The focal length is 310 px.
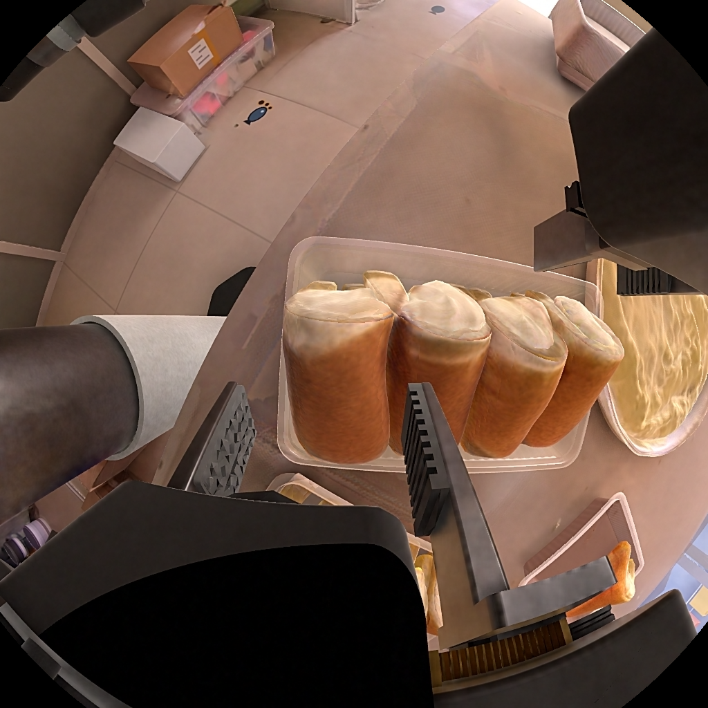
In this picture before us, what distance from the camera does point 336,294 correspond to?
15.0 centimetres

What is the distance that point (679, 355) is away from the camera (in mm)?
179

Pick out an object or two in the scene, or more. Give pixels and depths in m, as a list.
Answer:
- white box [181,145]: 0.879 m
- storage bin [191,106]: 0.840 m
- pastry [320,369]: 0.128 m
- carton [179,57]: 0.598 m

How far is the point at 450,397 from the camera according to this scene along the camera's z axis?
5.61 inches

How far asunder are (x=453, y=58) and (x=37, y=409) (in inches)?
17.43

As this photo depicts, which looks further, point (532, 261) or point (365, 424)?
point (532, 261)

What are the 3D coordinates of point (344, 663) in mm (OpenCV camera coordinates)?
(-1, 34, 21)

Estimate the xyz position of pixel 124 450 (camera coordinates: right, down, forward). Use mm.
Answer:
(-275, 115, 280)

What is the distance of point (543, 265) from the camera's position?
0.386ft

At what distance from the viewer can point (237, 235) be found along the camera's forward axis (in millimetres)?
1057

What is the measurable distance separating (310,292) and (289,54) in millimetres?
1661

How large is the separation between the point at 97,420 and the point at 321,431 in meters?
0.23

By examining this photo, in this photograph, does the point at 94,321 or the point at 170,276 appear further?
the point at 170,276

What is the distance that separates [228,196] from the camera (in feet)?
3.41

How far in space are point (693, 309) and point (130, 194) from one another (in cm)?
179.1

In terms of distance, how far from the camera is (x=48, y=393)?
15.1 centimetres

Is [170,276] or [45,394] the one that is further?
[170,276]

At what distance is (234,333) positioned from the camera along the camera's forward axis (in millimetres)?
194
